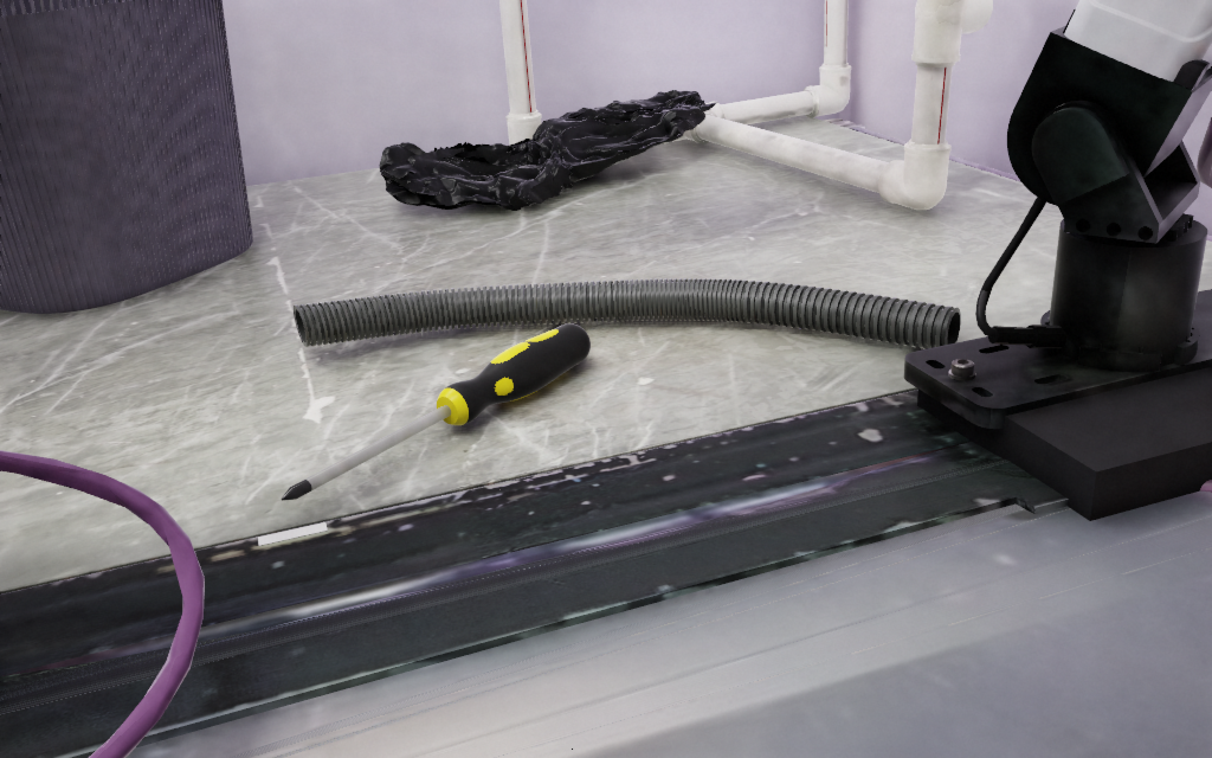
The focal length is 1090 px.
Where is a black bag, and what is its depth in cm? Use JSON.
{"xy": [439, 171], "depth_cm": 95.4}
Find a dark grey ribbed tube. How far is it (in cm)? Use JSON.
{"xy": [477, 303], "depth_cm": 67.0}
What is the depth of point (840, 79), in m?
1.205
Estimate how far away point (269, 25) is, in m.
1.054
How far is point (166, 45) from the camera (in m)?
0.765
